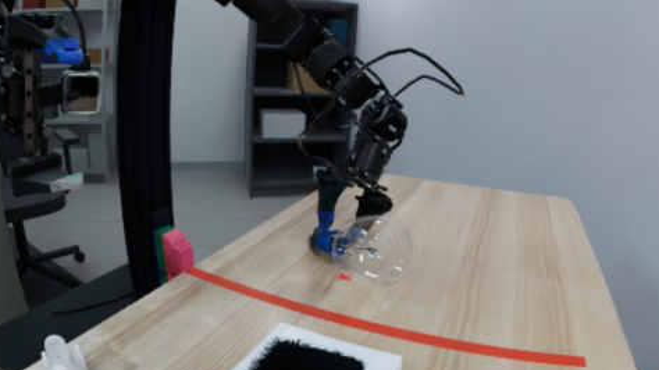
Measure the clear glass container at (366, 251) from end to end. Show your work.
Physical size ≈ 11.4 cm
Edges: (329, 251), (412, 251)
Size in the image = 412 - 329 = 83 px
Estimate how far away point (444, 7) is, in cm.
187.3
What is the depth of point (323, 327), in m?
0.453
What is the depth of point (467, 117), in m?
1.719
